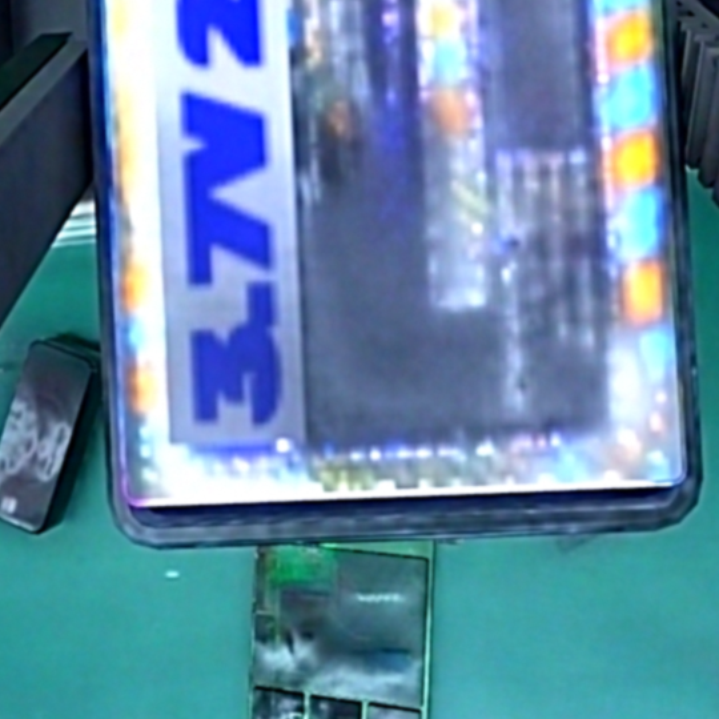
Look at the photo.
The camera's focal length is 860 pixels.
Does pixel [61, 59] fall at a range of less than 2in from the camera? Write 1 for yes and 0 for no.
0
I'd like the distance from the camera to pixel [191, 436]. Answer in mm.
Maybe 84mm.
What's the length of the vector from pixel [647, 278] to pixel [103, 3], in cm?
Just about 5.9cm.
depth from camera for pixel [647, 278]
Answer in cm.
8.1cm.
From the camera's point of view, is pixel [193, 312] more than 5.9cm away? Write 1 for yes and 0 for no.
1
